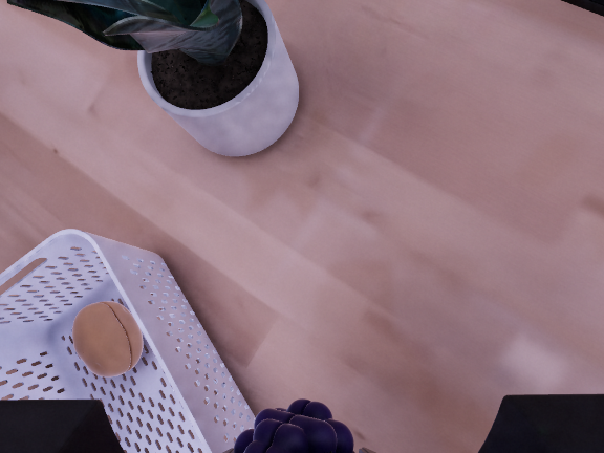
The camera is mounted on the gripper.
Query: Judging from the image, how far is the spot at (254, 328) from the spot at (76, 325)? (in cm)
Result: 12.7 centimeters
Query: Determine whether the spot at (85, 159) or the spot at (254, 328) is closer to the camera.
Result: The spot at (254, 328)
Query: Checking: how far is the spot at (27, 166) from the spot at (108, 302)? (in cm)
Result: 17.1 centimeters
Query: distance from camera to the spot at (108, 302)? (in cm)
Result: 24.8 centimeters
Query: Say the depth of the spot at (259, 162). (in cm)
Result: 27.2 centimeters
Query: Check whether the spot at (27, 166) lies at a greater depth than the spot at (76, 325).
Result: Yes
